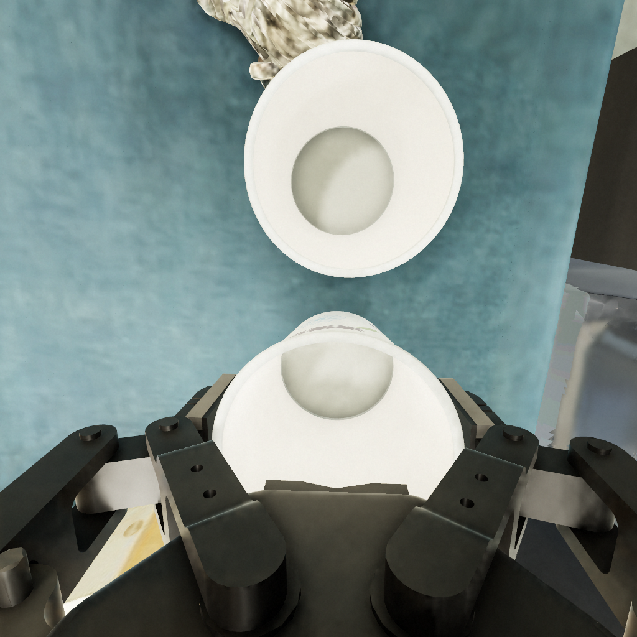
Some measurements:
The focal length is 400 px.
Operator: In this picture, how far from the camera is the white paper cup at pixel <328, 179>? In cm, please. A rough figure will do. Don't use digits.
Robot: Twenty centimetres
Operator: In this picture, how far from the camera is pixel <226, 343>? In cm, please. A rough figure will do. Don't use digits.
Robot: Twenty-three centimetres
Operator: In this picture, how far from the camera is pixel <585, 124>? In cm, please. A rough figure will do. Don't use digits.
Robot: Twenty centimetres
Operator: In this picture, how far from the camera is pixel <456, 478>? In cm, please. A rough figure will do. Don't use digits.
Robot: Eight centimetres
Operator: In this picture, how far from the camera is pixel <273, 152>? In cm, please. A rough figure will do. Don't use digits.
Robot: Sixteen centimetres
